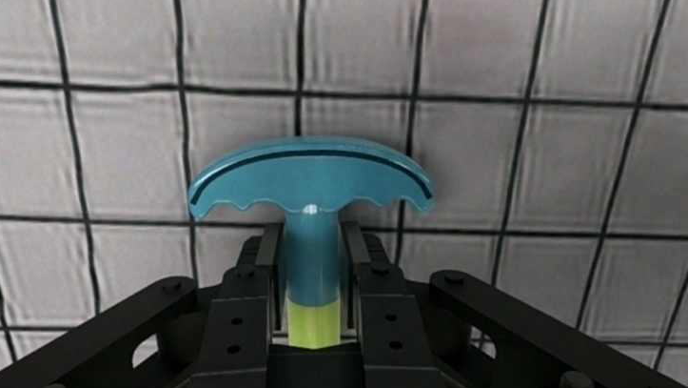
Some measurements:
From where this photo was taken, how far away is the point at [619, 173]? 6.7 inches
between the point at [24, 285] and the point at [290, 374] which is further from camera The point at [24, 285]
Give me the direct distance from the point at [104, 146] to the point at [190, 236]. 1.7 inches
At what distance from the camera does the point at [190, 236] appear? 6.4 inches
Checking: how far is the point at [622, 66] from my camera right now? 6.2 inches
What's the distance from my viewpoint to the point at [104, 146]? 5.9 inches
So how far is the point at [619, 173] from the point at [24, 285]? 8.9 inches
